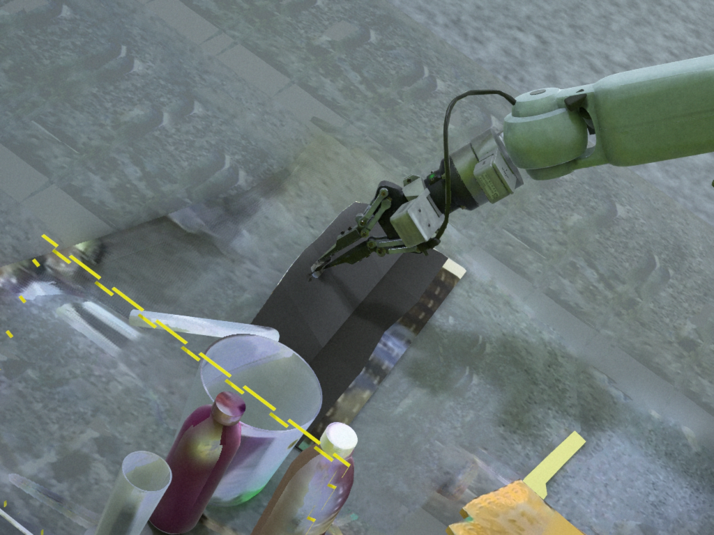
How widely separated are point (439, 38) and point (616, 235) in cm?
43.5

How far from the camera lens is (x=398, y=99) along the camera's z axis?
7.250 feet

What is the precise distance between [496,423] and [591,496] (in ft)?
0.450

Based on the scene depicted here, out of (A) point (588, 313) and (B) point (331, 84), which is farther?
(B) point (331, 84)

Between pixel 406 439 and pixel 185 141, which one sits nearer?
pixel 406 439

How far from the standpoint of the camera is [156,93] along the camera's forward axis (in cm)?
199.3

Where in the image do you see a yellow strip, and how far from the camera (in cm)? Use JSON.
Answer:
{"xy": [535, 479], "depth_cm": 175.9}

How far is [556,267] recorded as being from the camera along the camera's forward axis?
6.799ft

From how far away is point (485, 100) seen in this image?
2.301 m

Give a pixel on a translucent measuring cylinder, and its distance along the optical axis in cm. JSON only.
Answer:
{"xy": [140, 478], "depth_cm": 143.0}

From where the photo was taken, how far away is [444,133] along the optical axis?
1676 millimetres

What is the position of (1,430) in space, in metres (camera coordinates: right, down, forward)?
(-0.348, 0.159, 1.511)

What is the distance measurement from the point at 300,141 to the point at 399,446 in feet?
1.666

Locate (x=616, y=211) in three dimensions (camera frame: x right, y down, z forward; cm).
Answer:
(37.4, -8.1, 222.8)

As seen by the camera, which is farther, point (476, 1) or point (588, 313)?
point (476, 1)

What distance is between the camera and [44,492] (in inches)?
58.22

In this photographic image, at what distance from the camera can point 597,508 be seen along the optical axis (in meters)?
1.769

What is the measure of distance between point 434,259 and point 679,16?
103.0 cm

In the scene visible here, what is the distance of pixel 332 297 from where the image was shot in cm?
181.4
